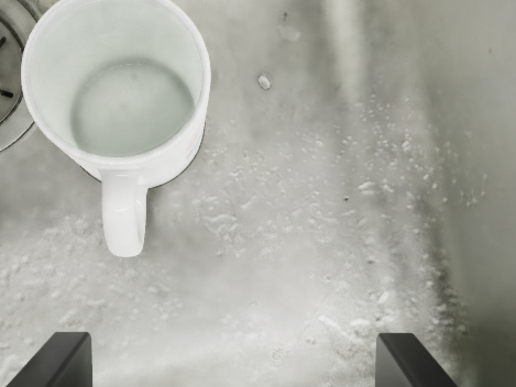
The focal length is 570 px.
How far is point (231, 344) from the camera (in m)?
0.33
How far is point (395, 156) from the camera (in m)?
0.34
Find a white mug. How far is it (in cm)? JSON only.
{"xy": [114, 115], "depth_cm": 24.9}
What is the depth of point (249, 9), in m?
0.35
